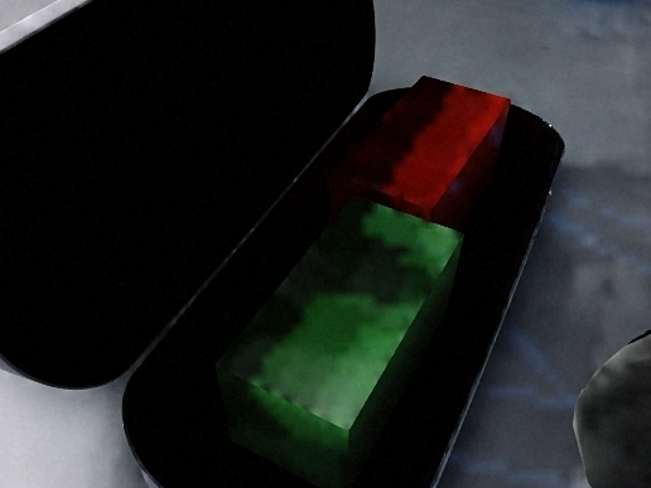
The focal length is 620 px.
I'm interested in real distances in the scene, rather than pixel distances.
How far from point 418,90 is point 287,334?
0.101 metres

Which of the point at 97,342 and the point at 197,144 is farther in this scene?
the point at 197,144

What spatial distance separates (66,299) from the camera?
0.137 meters

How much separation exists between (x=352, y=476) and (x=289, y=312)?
0.036 metres

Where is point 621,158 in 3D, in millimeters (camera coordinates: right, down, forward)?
(104, -30, 223)

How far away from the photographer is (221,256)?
0.509 ft

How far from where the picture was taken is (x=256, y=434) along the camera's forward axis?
0.129 m

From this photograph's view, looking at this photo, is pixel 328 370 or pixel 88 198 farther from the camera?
pixel 88 198

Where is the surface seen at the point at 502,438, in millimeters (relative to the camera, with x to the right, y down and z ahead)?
(41, 45, 144)

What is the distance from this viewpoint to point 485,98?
189 millimetres

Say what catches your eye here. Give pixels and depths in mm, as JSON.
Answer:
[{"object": "green rectangular block", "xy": [329, 357], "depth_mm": 120}]

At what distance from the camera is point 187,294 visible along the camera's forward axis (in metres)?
0.146

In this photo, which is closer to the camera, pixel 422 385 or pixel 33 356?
pixel 33 356

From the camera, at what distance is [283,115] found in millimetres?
201

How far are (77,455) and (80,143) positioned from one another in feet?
0.231

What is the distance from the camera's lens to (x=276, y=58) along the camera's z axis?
0.645ft

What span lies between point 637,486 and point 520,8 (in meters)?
0.286

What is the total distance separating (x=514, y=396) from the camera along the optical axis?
15.2 cm
